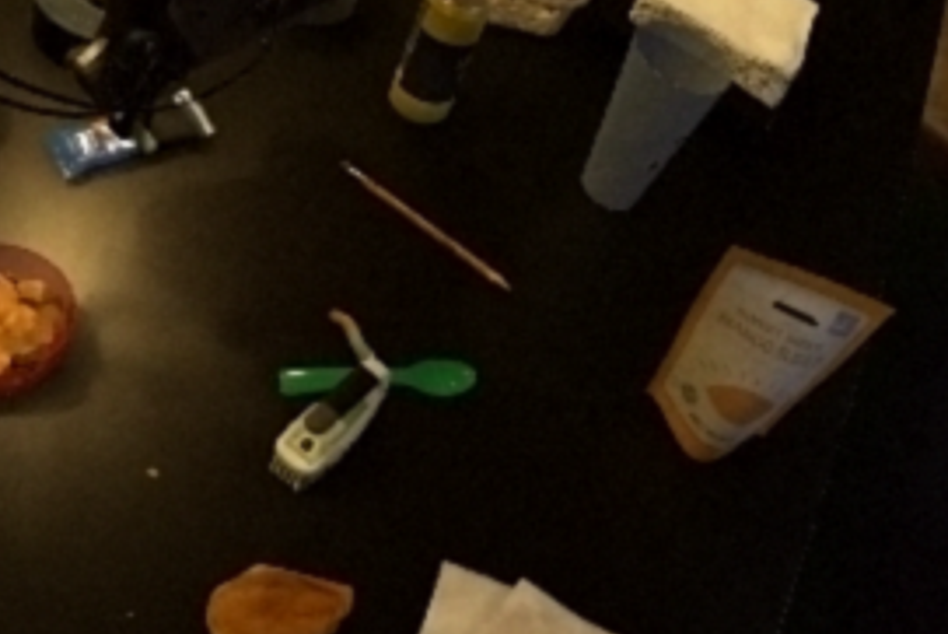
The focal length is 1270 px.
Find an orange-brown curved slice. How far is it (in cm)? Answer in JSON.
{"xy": [274, 600], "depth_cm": 84.1}
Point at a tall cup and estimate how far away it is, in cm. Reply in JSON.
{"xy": [645, 99], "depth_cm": 103.6}
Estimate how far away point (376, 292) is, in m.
1.031
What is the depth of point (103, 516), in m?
0.860
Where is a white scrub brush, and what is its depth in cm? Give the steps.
Position in the image: (369, 380)
Endpoints: (280, 477), (387, 370)
Span in the image = √((387 − 280)² + (477 − 370)²) = 151 px
True span ≈ 10.9 cm
Depth = focal length × true span / span in the image = 1270 × 10.9 / 151 = 91.7 cm
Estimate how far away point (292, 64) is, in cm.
117.3
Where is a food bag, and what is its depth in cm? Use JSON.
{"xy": [729, 348], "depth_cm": 93.6}
